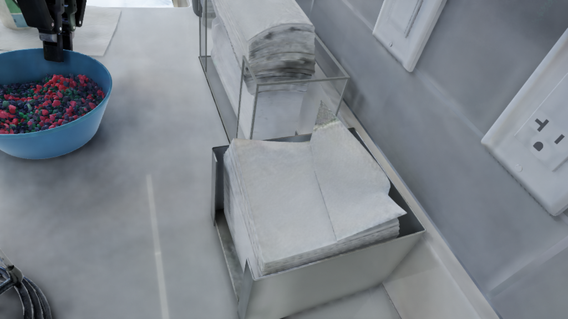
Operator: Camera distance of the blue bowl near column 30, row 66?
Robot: 18.9in
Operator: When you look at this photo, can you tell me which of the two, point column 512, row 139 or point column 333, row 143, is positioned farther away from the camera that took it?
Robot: point column 333, row 143
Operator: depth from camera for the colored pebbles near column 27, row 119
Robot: 17.0in
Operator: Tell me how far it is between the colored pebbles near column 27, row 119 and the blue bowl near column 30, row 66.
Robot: 3.8in
